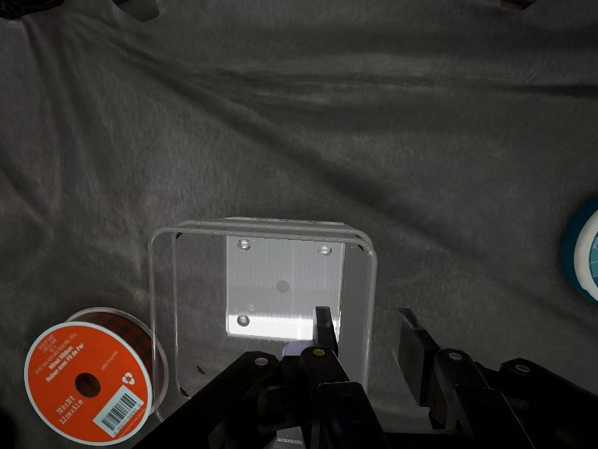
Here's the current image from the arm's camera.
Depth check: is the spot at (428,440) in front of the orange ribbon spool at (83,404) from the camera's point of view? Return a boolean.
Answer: true
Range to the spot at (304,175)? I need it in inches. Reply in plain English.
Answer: About 9.6 inches from the camera.
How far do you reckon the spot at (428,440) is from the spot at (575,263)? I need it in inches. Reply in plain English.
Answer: I'd say 7.6 inches.
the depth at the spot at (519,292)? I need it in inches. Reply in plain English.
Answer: 9.6 inches from the camera.
